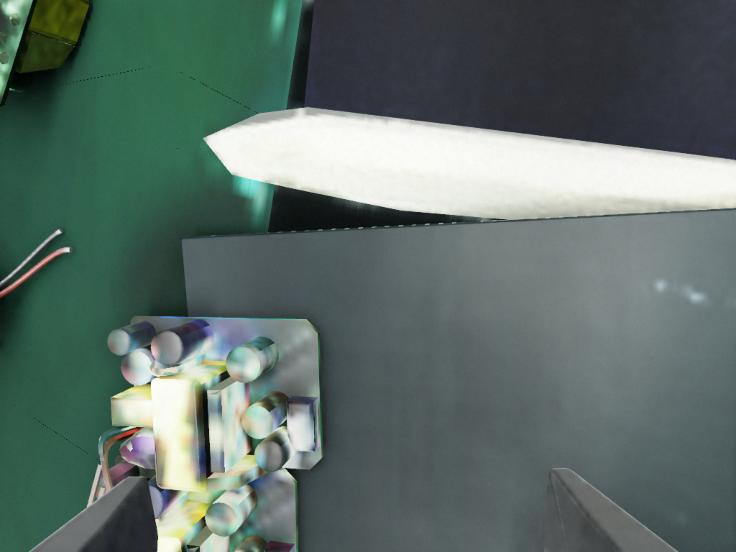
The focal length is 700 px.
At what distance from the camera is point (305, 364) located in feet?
0.526

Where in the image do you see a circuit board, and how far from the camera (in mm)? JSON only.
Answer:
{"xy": [246, 389], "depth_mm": 162}

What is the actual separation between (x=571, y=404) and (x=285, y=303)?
0.222 ft

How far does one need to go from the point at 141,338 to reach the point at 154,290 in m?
0.020

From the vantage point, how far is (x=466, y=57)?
151 mm

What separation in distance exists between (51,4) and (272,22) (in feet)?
0.166

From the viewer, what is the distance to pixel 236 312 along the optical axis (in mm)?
166

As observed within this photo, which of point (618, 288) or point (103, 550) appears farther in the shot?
point (618, 288)

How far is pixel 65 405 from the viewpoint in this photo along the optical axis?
0.189m

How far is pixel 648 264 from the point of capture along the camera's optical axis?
143mm

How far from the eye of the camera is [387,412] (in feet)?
0.525

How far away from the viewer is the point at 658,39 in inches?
5.58

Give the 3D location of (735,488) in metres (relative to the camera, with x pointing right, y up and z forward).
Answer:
(0.076, -0.044, 0.144)

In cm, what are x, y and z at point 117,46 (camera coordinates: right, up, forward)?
(-6.2, 5.7, 17.3)

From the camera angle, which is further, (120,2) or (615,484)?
(120,2)

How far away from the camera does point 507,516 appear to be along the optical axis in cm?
15.6

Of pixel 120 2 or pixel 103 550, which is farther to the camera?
pixel 120 2

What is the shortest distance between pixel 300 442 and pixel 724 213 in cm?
10.1
